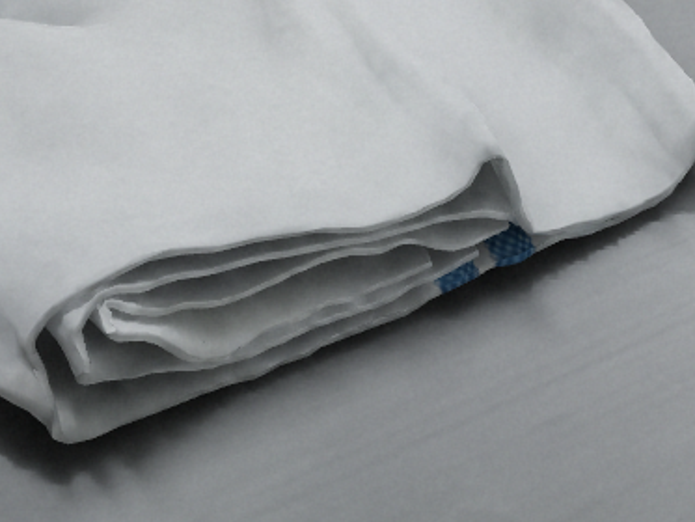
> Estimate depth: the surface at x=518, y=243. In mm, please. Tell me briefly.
Roughly 450 mm from the viewpoint.
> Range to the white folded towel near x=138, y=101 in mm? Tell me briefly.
445 mm.
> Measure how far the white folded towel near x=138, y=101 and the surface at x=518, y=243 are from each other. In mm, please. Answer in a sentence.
That's roughly 89 mm.
